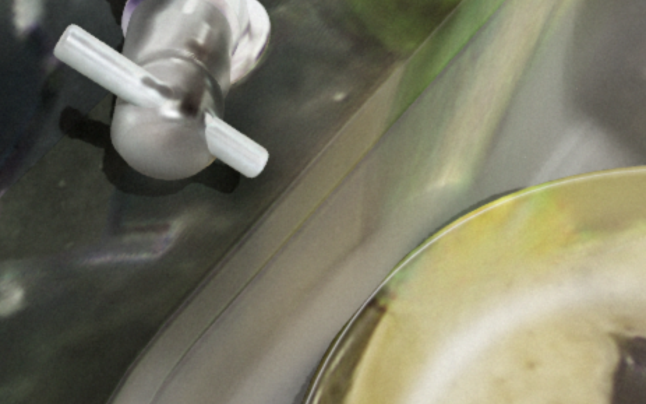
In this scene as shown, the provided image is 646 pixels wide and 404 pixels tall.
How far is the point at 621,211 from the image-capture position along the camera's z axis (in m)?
0.289

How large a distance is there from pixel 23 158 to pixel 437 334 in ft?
0.596

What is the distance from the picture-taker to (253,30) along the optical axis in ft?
0.753

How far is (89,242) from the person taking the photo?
0.211m

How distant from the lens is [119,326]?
0.639ft

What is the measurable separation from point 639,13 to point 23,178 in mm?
280

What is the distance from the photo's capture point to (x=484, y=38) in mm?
248

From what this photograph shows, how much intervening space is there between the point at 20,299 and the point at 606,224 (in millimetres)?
230

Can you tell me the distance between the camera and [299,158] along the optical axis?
8.18 inches

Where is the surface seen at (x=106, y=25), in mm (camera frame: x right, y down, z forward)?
(-72, -59, 224)

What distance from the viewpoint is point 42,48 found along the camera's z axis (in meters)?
0.211

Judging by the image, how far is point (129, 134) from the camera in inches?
6.48

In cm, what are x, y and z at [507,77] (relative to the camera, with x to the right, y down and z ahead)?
(7.1, -4.9, 27.2)

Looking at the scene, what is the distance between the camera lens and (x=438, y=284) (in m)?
0.294

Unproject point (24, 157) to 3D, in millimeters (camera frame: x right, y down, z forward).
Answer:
(-101, -15, 227)
